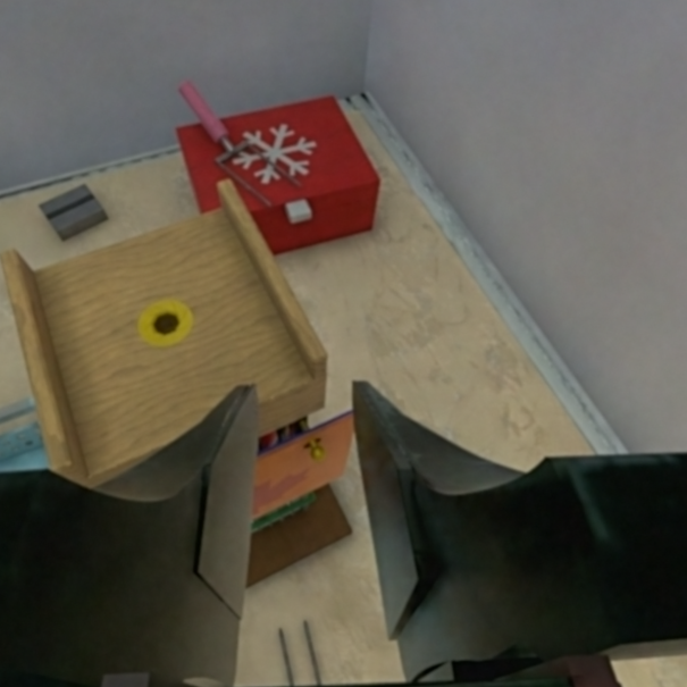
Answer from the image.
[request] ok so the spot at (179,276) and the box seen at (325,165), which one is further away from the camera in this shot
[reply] box seen at (325,165)
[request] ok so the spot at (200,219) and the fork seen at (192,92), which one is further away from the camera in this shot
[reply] fork seen at (192,92)
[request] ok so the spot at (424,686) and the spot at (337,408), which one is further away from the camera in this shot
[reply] spot at (337,408)
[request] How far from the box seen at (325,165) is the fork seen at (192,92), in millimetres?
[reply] 183
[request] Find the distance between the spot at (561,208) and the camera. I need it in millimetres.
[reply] 550
